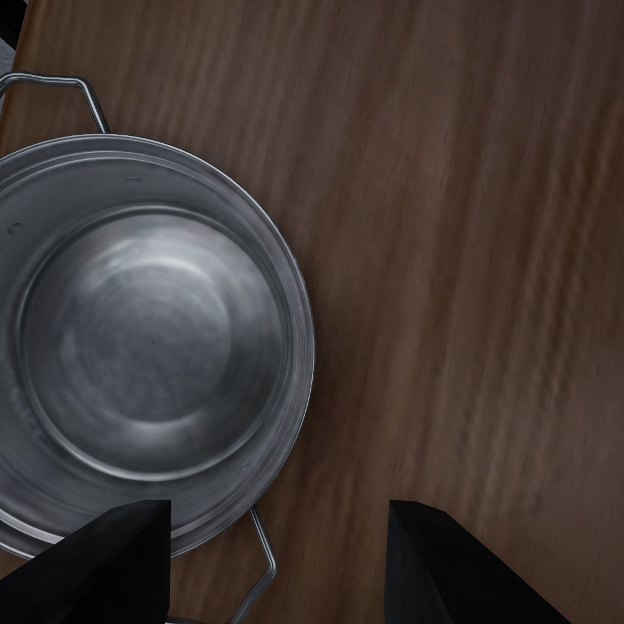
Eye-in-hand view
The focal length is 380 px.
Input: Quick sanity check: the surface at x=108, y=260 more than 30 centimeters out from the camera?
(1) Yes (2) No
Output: 2
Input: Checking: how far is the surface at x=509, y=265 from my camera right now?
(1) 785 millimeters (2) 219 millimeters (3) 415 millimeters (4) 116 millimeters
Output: 4
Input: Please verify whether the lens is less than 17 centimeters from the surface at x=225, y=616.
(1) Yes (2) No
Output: 1
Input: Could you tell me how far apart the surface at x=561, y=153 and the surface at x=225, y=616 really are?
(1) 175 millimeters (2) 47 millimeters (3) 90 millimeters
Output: 1
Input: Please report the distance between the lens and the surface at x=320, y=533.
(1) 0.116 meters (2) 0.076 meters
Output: 1
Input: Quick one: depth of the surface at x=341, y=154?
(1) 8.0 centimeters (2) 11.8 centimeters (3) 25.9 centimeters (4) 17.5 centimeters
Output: 2
